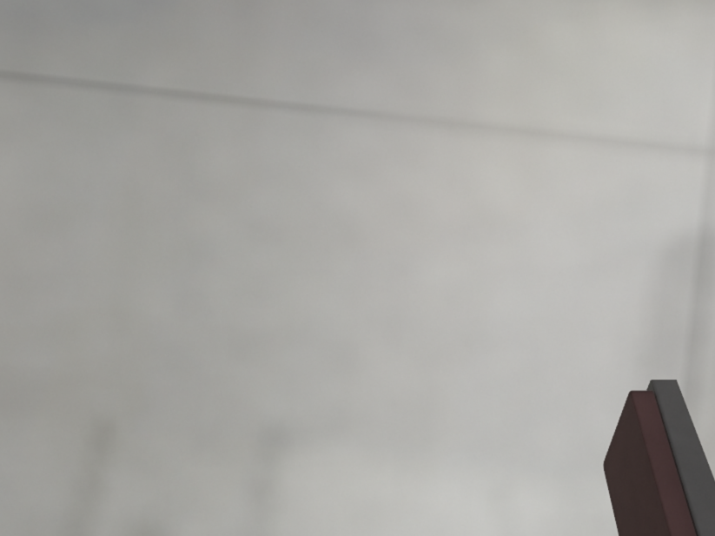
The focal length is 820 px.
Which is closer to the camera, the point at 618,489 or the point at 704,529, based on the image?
the point at 704,529

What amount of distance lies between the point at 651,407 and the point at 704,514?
0.016m

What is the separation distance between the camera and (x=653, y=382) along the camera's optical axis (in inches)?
4.37

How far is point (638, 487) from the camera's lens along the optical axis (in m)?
0.107

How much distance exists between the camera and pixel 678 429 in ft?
0.346

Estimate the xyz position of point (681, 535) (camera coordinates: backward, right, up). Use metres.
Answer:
(-0.096, 0.038, -0.031)

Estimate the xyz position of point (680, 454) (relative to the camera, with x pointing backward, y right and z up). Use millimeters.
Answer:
(-103, 41, -24)

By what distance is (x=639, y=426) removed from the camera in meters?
0.107

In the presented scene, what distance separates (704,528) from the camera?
9.6 cm

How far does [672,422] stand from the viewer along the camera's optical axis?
0.349 feet

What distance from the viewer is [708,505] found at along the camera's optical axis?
0.321ft

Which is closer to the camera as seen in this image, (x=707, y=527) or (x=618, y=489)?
(x=707, y=527)

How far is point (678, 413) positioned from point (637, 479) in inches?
0.40

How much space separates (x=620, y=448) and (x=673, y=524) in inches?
0.75

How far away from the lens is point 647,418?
10.8 cm

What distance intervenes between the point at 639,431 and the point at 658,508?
0.011 metres

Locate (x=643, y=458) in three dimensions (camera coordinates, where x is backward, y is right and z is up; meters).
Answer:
(-0.106, 0.037, -0.025)

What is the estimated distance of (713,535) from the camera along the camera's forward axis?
0.095 metres
